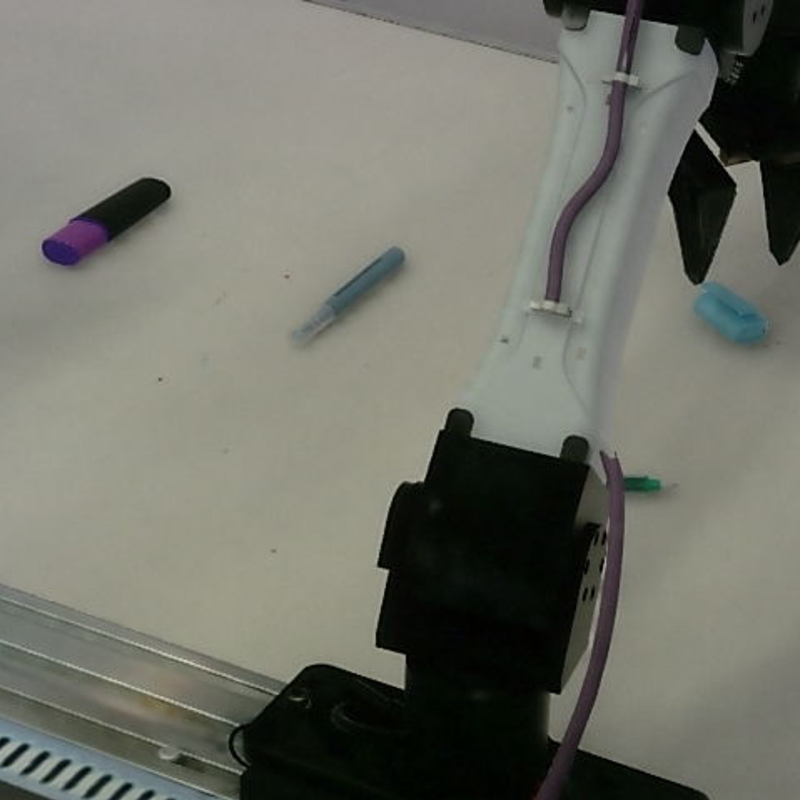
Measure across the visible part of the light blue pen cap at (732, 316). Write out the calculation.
Real size ≈ 4.5 cm
Opposite edges: (699, 294), (763, 336)
Size in the image = √((763 - 699)² + (336 - 294)²) = 77 px
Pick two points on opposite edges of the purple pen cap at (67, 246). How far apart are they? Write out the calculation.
Real size ≈ 3.5 cm
Opposite edges: (48, 260), (98, 227)
Size in the image = √((98 - 48)² + (260 - 227)²) = 60 px
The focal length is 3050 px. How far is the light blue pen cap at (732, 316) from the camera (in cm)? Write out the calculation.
Depth = focal length × real size / size in the image = 3050 × 4.5 / 77 = 178.2 cm
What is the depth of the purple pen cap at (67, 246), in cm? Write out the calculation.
Depth = focal length × real size / size in the image = 3050 × 3.5 / 60 = 177.9 cm
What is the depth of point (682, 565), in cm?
151.0
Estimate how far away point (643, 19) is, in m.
1.31
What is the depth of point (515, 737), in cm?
127.0
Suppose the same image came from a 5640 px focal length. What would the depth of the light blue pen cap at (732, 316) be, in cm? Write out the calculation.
Depth = focal length × real size / size in the image = 5640 × 4.5 / 77 = 329.6 cm
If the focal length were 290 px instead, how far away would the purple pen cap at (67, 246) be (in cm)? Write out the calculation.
Depth = focal length × real size / size in the image = 290 × 3.5 / 60 = 16.9 cm
